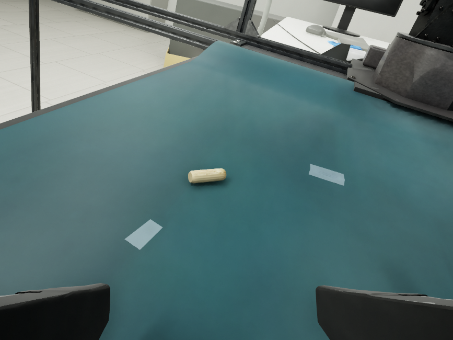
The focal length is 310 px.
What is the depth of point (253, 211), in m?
0.184
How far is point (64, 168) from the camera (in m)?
0.182
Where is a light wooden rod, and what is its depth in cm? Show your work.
Location: (206, 177)
Edges: (188, 177), (226, 173)
Apparent size = √((226 − 188)² + (177 − 173)²) = 38 px
Real size ≈ 2.5 cm
Distance from the camera = focal length × real size / apparent size = 310 × 2.5 / 38 = 20.4 cm
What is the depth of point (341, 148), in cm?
29.0
